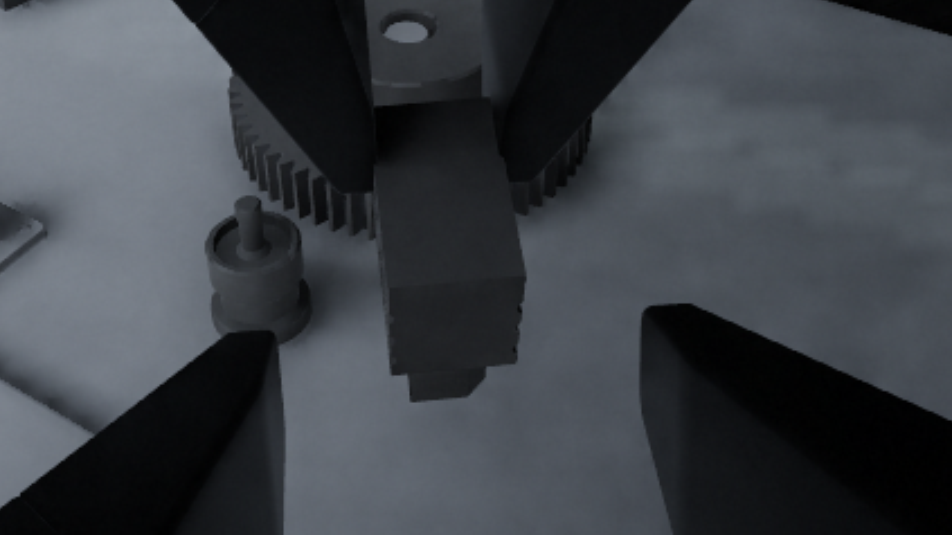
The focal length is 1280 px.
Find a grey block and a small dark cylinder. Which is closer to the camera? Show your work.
Grey block: pixel (419, 192), depth ≈ 11.8 cm
Small dark cylinder: pixel (246, 268), depth ≈ 17.7 cm
Comparison: 11.8 < 17.7
Answer: grey block
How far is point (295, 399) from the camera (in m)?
0.178
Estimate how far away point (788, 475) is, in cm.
7.8
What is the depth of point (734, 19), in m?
0.249
